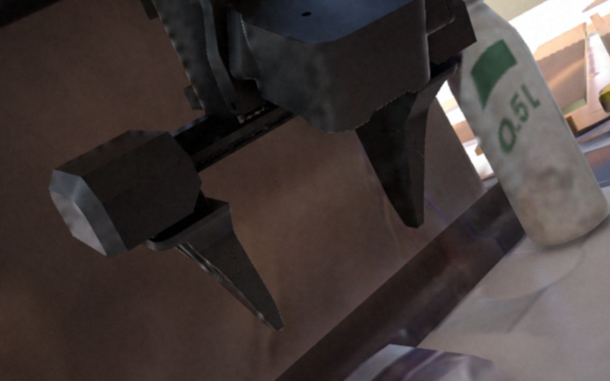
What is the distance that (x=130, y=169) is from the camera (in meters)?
0.223

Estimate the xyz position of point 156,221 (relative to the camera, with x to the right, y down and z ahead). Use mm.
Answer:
(-50, 10, 224)

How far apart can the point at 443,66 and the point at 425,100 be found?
0.018 metres

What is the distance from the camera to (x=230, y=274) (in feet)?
0.857

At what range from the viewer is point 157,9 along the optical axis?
25.6 centimetres

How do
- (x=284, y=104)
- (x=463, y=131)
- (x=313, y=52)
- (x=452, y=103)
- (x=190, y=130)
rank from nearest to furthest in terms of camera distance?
(x=313, y=52) < (x=284, y=104) < (x=190, y=130) < (x=463, y=131) < (x=452, y=103)

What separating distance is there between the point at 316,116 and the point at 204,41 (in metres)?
0.062

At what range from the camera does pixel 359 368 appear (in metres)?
0.388

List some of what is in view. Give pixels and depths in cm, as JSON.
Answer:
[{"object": "bottle", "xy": [506, 76], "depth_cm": 46.0}, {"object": "narrow brown strip", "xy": [605, 31], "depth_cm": 142.3}]

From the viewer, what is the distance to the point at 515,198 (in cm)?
48.9

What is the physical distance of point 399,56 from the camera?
8.27 inches

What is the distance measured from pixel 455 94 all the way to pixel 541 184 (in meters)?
0.089

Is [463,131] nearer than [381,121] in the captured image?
No

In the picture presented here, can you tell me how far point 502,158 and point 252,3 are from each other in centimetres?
30.1

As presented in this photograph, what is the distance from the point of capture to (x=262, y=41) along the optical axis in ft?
0.699

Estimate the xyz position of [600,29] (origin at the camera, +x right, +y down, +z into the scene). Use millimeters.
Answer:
(661, -361, 1497)

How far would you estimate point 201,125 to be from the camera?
258 mm

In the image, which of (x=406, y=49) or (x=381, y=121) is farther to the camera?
(x=381, y=121)
